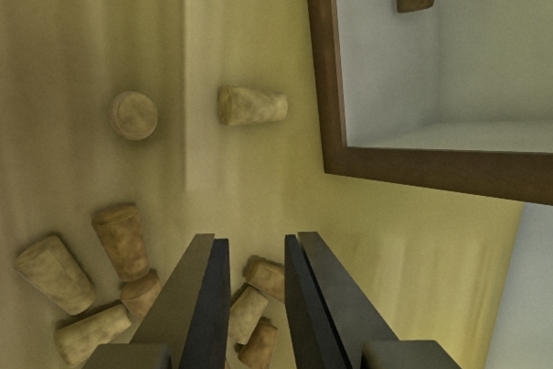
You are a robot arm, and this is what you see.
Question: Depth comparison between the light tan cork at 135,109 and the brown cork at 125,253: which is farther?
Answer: The brown cork

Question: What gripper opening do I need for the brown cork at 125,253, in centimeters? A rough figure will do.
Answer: 2 centimeters

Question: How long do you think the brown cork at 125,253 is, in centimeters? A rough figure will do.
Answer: 4 centimeters

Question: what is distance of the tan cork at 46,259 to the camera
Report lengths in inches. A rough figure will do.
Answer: 6 inches

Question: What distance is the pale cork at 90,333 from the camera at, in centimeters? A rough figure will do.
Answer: 18 centimeters

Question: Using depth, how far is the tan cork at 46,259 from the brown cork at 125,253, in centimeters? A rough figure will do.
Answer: 3 centimeters

